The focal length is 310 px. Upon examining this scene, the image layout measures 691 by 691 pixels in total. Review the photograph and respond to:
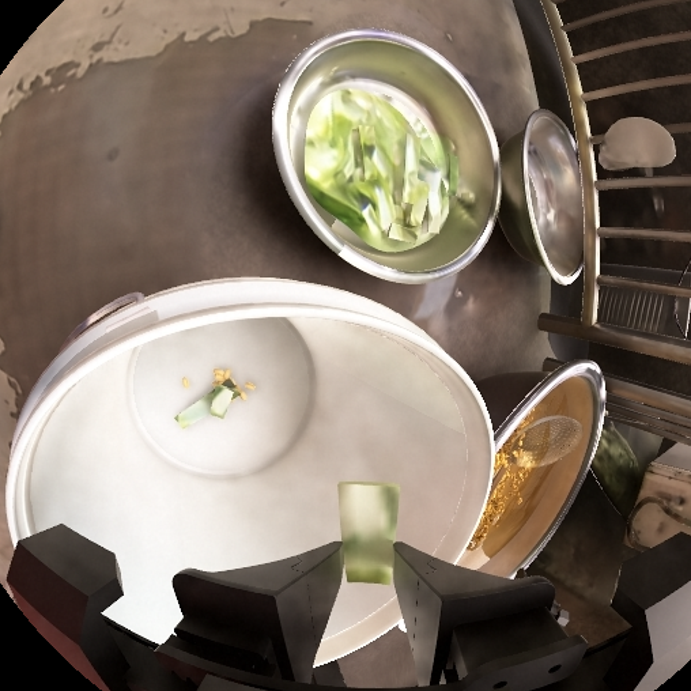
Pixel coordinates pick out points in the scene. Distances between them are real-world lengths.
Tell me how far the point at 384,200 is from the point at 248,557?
1.434 feet

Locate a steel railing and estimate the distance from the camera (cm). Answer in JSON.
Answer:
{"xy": [605, 332], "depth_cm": 50.7}

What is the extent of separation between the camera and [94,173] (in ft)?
0.79

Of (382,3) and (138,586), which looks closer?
(138,586)

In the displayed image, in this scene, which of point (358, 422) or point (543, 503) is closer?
point (358, 422)

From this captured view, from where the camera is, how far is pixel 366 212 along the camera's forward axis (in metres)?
0.36

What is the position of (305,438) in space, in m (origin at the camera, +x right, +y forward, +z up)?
(-0.055, 0.410, -0.126)

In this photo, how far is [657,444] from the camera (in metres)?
0.70

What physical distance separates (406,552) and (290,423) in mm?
337

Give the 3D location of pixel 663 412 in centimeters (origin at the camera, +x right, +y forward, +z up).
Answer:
(78.1, 47.8, -18.7)

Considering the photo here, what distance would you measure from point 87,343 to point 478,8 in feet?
3.11

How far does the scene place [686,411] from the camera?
1.195ft

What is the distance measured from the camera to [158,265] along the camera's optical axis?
1.012ft

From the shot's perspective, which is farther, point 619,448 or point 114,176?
point 619,448

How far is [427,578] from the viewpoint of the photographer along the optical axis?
0.06m

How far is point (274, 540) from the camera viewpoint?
28.9cm

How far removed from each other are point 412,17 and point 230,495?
2.746ft

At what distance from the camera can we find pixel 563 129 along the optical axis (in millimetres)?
419
